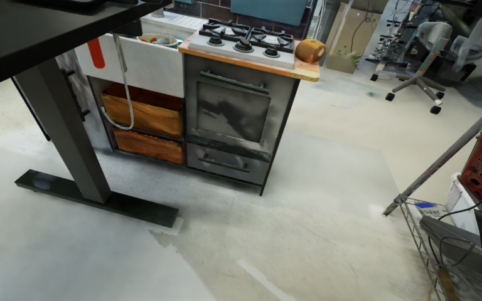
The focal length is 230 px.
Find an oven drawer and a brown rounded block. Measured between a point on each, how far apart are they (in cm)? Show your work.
Oven drawer: pixel (202, 155), depth ≈ 91.9 cm
Brown rounded block: pixel (309, 48), depth ≈ 64.4 cm
Gap in the image plane ≈ 45.9 cm
Depth gap = 91.9 - 64.4 = 27.5 cm
Distance = √(gap in the image plane² + depth gap²) = √(45.9² + 27.5²) = 53.5 cm
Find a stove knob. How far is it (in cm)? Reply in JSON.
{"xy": [248, 46], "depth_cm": 62.7}
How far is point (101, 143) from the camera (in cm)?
101.0
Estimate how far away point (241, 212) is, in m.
0.94
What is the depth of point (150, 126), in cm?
87.7
